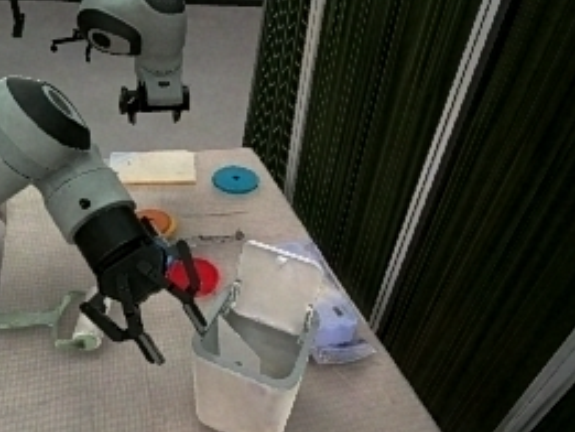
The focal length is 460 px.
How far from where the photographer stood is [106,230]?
48.1cm

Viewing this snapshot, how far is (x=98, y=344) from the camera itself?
0.701 m

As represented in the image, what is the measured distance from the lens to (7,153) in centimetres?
41.0

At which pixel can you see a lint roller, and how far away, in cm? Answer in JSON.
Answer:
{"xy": [89, 336], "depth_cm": 68.3}

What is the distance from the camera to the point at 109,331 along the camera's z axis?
1.563 ft

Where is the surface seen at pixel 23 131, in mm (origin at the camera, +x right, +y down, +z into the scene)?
(-252, -77, 408)

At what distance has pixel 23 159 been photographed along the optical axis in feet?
1.379

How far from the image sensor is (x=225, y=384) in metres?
0.553

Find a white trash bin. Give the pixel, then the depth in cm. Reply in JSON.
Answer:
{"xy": [287, 336], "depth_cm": 67.6}

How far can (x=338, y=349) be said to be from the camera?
0.758 metres

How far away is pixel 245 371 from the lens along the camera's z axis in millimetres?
532

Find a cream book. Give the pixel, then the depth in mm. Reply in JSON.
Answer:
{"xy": [153, 175], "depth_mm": 1113}

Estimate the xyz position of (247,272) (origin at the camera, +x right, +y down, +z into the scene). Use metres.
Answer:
(-0.065, 0.078, 0.615)
